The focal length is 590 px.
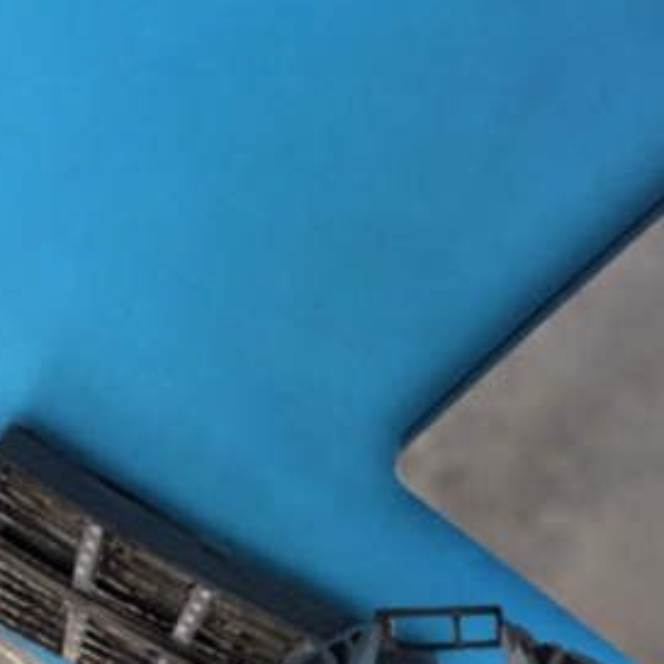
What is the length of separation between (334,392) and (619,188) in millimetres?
84

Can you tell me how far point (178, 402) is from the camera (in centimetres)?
15.5

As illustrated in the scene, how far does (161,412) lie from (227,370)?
0.02m

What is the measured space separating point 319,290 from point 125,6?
8.7 cm

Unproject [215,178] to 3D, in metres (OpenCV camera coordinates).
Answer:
(-0.028, -0.036, 0.135)

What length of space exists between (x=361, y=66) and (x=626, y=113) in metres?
0.06

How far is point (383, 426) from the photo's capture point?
0.15 m

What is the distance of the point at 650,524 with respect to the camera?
0.13m

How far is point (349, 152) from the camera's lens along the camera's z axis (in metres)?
0.13

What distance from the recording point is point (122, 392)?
0.16 metres

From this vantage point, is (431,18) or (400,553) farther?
(400,553)

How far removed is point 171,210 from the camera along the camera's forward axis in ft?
0.45

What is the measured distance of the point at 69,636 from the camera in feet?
0.57

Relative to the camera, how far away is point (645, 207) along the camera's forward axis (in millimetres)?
121

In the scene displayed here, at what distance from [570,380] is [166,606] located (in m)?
0.13

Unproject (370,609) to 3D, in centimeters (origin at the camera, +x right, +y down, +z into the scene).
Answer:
(1.1, 8.7, 17.1)

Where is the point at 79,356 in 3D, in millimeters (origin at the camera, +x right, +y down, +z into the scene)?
(-70, 4, 155)

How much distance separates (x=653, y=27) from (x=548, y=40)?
0.080 ft

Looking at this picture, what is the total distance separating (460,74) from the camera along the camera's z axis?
0.391ft
